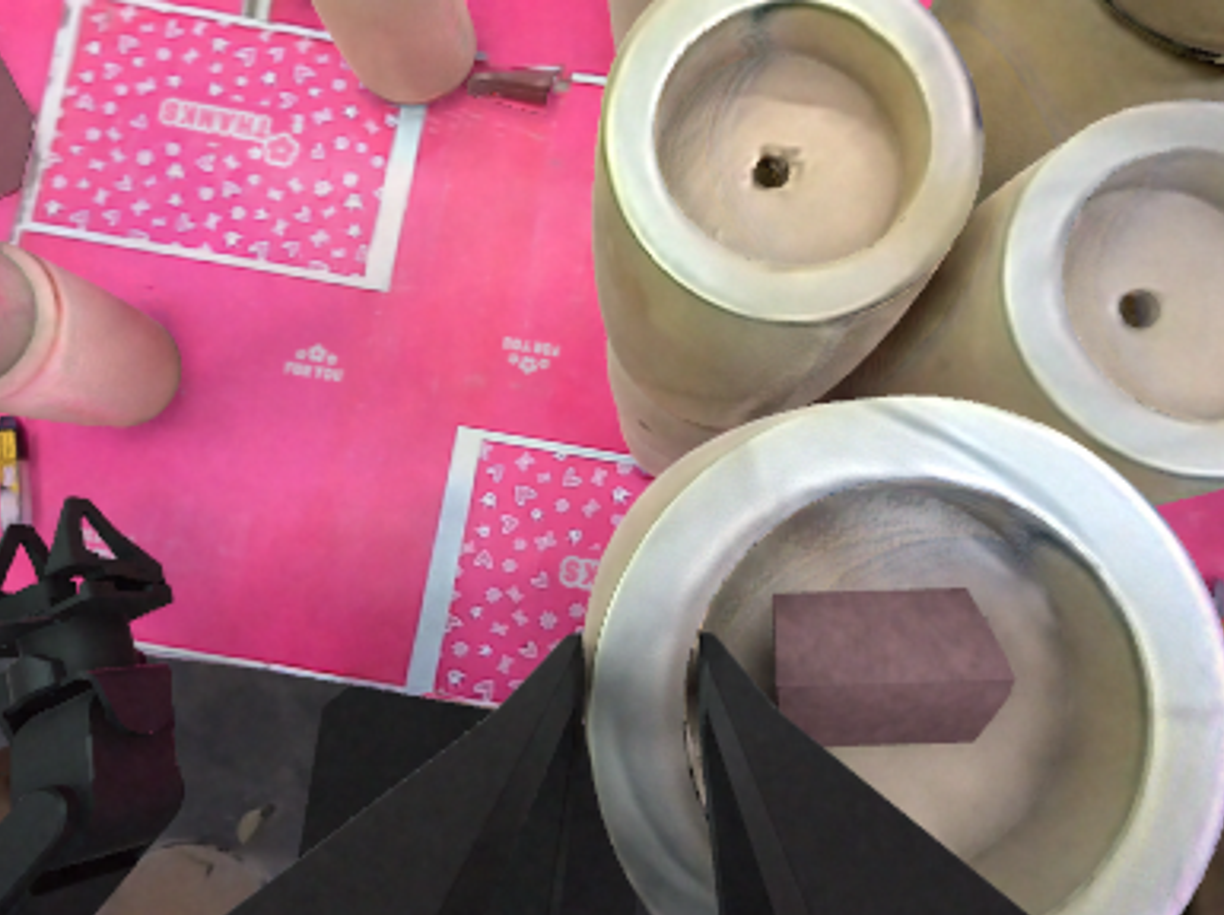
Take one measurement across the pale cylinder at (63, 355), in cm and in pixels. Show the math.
Actual size ≈ 13.0 cm
Opposite edges: (41, 419), (89, 282)
Size in the image = sqrt((89 - 41)^2 + (419 - 282)^2) = 145 px
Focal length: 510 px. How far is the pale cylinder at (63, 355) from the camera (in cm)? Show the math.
Distance = focal length * actual size / size in the image = 510 * 13.0 / 145 = 45.7 cm
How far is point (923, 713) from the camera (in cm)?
10.7
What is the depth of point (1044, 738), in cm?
11.4
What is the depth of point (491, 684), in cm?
53.1
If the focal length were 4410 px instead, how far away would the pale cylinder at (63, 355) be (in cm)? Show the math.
Distance = focal length * actual size / size in the image = 4410 * 13.0 / 145 = 395.4 cm
